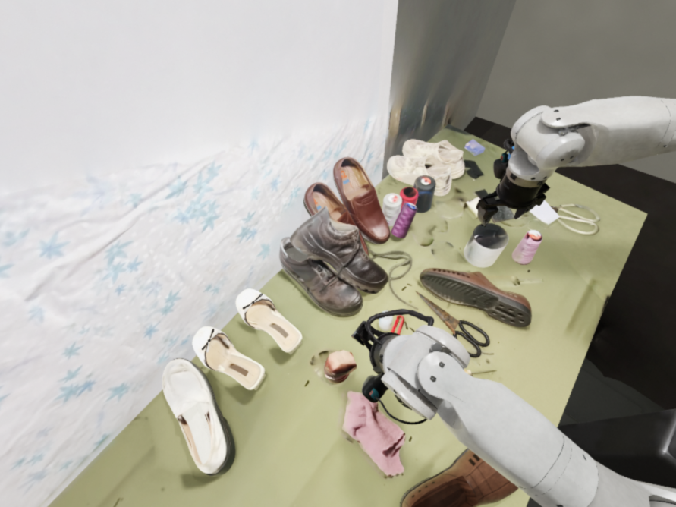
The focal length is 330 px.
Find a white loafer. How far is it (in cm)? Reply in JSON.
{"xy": [216, 454], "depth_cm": 67.7}
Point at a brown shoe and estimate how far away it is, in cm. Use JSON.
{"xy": [468, 482], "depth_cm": 60.1}
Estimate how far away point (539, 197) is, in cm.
72.8
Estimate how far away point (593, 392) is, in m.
1.205
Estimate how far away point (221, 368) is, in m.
0.826
